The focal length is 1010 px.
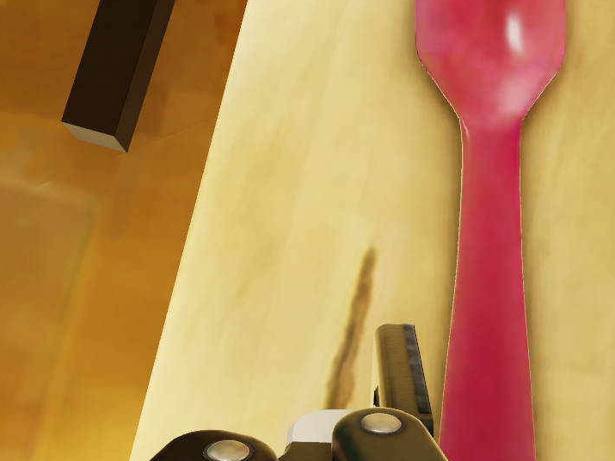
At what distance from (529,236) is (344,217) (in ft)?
0.13

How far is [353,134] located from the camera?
8.85 inches

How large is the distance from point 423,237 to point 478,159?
0.02m

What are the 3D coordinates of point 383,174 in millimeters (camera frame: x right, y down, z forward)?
(17, -12, 223)

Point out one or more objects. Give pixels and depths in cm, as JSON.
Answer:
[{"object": "pink spoon", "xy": [460, 17], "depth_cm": 22.5}]

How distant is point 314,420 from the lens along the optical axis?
136 millimetres

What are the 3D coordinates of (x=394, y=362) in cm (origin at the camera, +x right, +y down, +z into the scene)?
(1.3, 1.9, 14.8)

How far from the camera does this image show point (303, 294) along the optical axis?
21.9 centimetres

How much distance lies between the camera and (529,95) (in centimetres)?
21.7

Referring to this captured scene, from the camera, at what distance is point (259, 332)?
0.22 metres

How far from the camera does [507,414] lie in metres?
0.21

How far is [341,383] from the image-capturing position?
8.49 inches

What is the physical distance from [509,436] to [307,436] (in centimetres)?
8.8

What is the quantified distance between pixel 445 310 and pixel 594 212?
0.130ft

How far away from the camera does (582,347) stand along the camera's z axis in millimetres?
216
